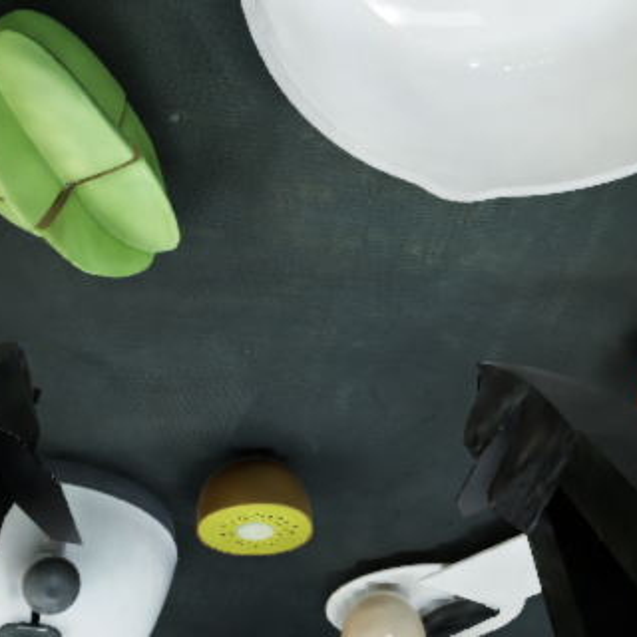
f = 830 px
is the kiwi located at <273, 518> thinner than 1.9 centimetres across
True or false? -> False.
